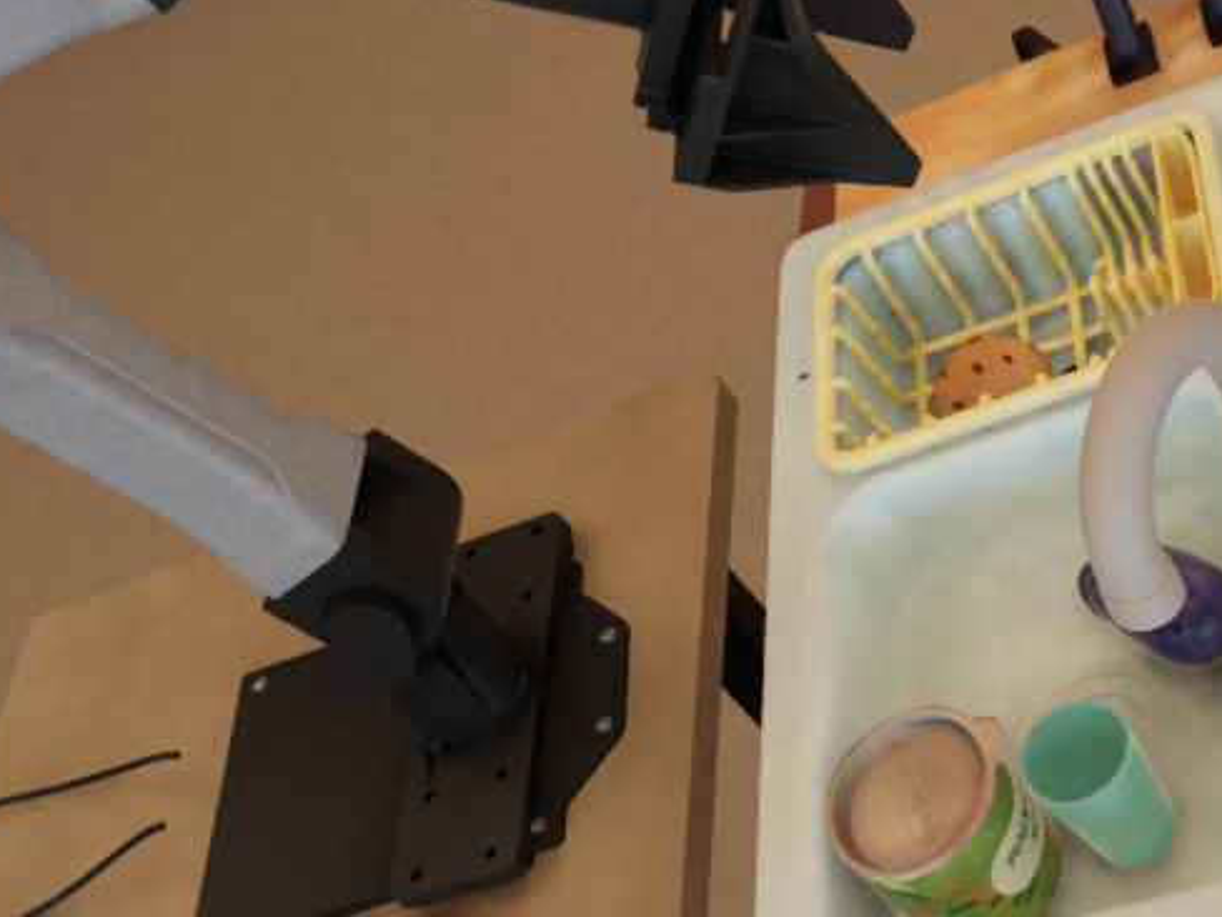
Estimate the teal cup's real width, not how big it looks in the image. Report lengths in cm.
Answer:
3.7
Along whichever side is longest, how long is the teal cup (cm)?
Answer:
6.2
Tell which is farther away: the teal cup or the yellow dish rack.
Answer:
yellow dish rack
